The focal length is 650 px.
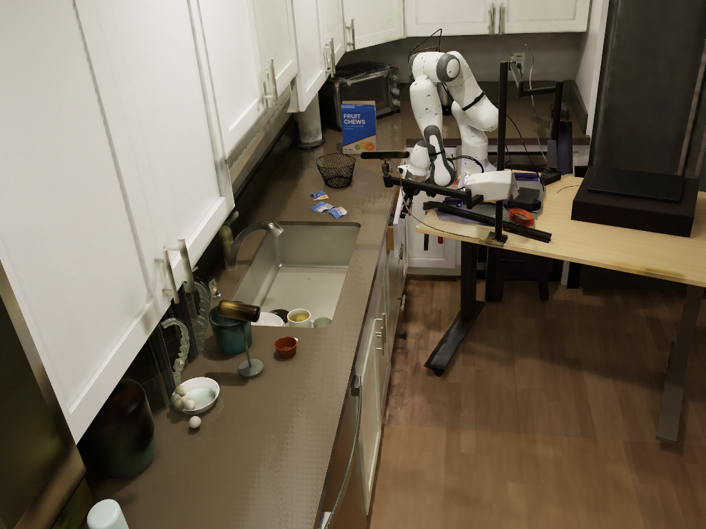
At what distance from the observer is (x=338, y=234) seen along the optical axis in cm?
270.6

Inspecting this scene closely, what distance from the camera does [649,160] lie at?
321.8 cm

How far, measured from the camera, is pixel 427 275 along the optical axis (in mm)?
3971

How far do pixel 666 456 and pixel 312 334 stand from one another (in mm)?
1660

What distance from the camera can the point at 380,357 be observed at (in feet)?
9.06

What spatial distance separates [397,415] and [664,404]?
1156mm

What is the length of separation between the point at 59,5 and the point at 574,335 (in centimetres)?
296.9

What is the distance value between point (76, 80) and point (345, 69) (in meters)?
2.70

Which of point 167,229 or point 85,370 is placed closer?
point 85,370

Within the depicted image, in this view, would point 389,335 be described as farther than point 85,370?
Yes

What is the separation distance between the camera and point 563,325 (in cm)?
346.6

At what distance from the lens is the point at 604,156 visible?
10.641ft

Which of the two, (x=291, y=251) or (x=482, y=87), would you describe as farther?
(x=482, y=87)

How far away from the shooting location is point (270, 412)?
5.739 ft

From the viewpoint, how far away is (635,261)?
2381mm

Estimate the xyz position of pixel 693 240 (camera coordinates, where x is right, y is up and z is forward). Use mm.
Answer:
(1292, 90, 2474)

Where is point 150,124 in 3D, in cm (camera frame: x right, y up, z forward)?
(-41.9, 29.1, 135.0)
